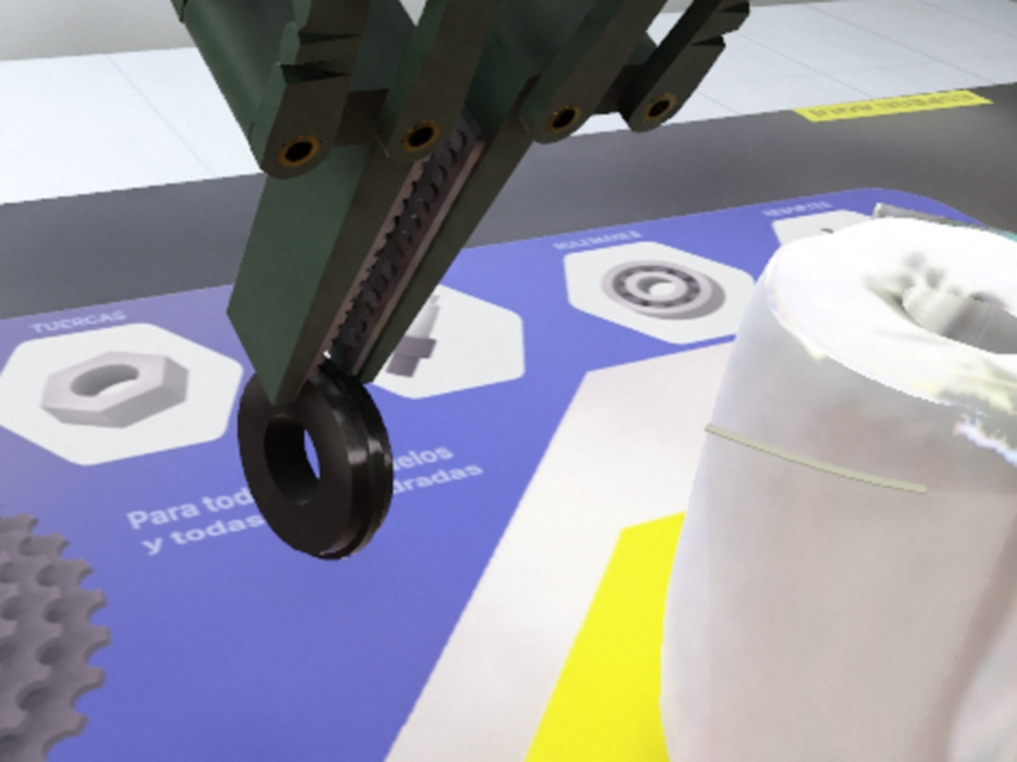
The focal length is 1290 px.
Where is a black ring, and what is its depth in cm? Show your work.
Position in the image: (340, 432)
Opposite edges: (300, 388), (340, 558)
Span in the image = √((340 - 300)² + (558 - 388)²) = 175 px
Physical span ≈ 3.4 cm
Depth = focal length × physical span / span in the image = 1290 × 3.4 / 175 = 25.1 cm
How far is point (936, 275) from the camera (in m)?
0.234
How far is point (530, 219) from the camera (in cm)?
52.6
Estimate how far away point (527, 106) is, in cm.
19.5
